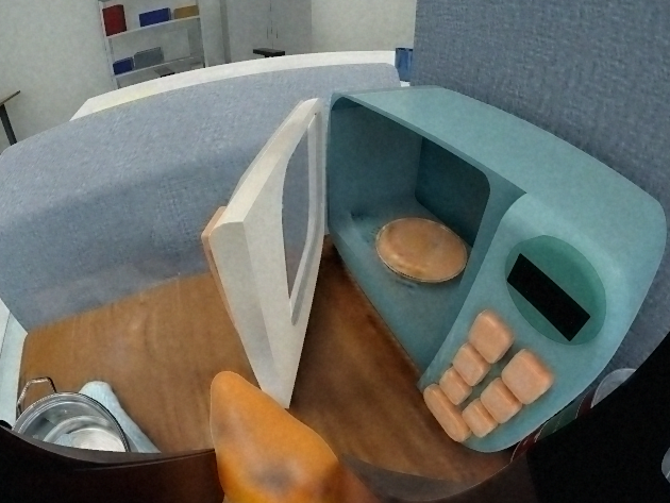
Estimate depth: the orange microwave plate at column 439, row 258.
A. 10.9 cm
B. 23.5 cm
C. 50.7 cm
B. 23.5 cm
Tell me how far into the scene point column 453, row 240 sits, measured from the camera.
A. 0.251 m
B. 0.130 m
A. 0.251 m
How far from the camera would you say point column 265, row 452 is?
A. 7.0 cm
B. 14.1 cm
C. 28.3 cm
A. 7.0 cm
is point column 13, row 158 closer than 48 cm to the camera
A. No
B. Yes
B. Yes
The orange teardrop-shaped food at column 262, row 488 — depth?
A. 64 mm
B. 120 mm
A. 64 mm
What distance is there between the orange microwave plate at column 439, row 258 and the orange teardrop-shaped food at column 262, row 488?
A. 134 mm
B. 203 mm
B. 203 mm
